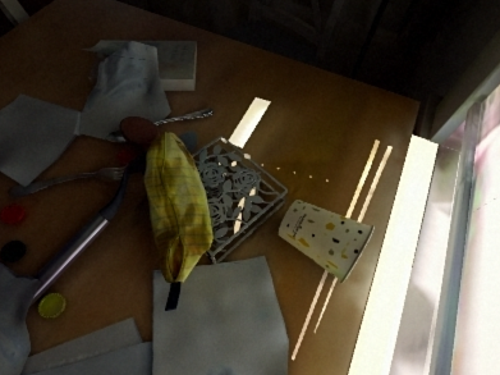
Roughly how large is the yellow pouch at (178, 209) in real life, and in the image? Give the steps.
Physical span: about 19.2 cm
Opposite edges: (165, 131), (189, 272)
Span in pixels = sqrt((189 - 165)^2 + (272 - 131)^2) = 143 px
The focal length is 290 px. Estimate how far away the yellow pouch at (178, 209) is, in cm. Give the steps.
Distance = focal length * physical span / span in pixels = 290 * 19.2 / 143 = 38.9 cm
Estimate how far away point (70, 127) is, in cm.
51.5
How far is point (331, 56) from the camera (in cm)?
126.1
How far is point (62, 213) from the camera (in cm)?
44.8
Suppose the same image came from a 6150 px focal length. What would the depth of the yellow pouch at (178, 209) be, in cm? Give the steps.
Distance = focal length * physical span / span in pixels = 6150 * 19.2 / 143 = 825.7 cm
